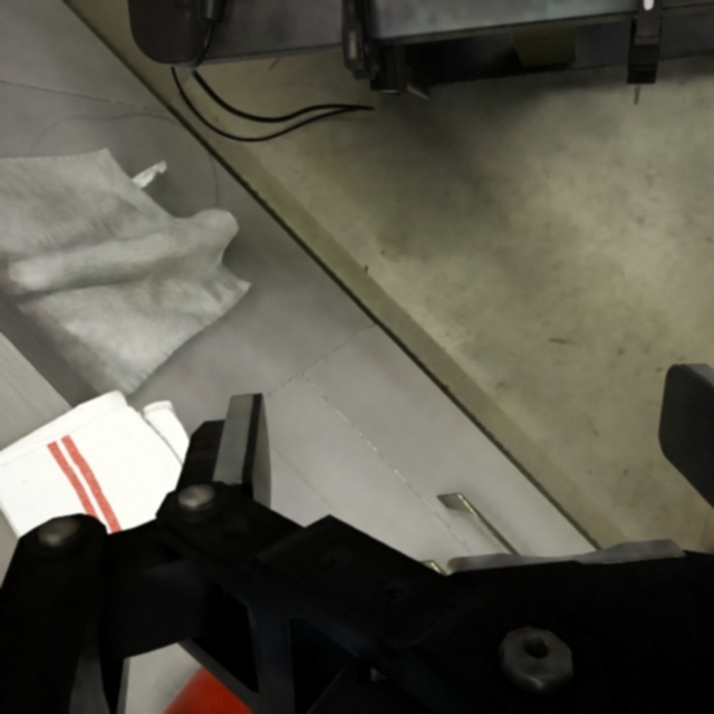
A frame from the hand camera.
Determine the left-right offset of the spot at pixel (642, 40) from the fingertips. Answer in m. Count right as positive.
0.193
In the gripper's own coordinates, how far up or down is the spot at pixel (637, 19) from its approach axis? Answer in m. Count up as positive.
0.094
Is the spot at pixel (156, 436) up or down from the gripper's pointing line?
down
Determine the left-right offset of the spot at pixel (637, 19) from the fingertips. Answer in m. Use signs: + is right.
0.186
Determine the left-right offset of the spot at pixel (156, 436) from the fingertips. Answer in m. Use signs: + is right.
-0.146
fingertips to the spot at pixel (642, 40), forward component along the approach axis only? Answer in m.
0.365
